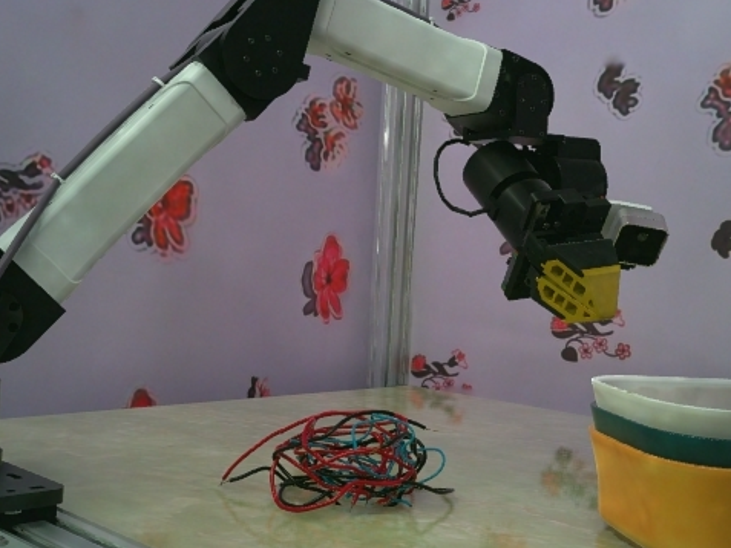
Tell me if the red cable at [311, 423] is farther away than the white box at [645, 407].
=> Yes
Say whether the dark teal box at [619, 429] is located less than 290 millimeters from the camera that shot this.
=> No
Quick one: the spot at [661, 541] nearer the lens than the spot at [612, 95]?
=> Yes
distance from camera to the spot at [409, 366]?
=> 1454 millimeters
